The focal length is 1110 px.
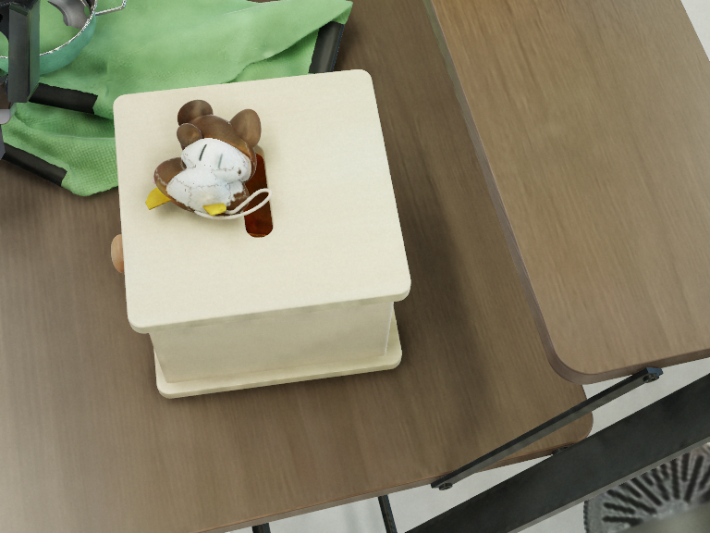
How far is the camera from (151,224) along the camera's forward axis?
60.5 centimetres

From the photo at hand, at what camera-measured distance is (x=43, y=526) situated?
640 mm

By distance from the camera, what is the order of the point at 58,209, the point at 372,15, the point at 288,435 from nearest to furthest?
1. the point at 288,435
2. the point at 58,209
3. the point at 372,15

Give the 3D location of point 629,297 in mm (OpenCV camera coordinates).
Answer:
(142, 16, 576)

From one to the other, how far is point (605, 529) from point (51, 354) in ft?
2.854

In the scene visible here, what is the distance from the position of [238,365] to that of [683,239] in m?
0.264

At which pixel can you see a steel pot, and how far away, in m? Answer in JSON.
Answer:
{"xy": [47, 62], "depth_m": 0.759}

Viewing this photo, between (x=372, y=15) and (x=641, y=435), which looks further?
(x=372, y=15)

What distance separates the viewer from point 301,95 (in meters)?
0.645

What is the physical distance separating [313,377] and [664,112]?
0.258m

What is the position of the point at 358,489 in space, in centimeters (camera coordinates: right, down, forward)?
(0.2, 13.2, 65.6)

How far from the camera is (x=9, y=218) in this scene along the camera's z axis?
0.728 m

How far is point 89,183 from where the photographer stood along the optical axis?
2.414ft

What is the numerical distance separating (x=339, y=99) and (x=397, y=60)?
16.3cm

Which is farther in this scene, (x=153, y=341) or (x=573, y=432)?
(x=573, y=432)

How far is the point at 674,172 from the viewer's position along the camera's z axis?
612 mm

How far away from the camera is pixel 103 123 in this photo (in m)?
0.760

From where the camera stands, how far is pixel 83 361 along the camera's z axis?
68.6cm
